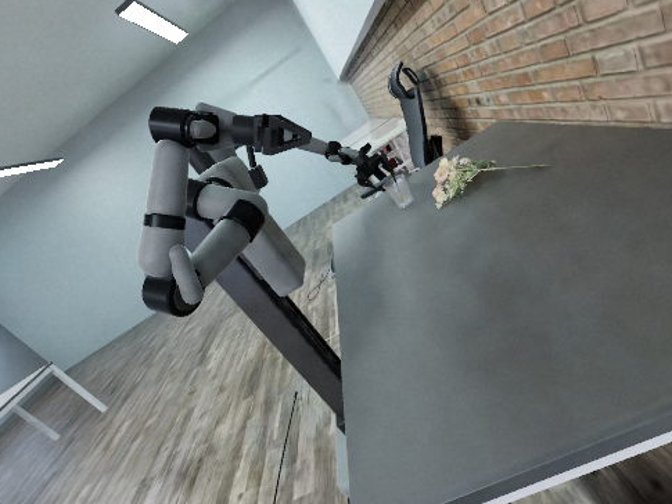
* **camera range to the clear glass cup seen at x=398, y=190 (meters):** 1.11
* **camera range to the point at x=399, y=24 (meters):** 1.75
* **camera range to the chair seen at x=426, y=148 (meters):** 1.72
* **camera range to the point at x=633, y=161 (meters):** 0.66
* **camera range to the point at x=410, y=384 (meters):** 0.53
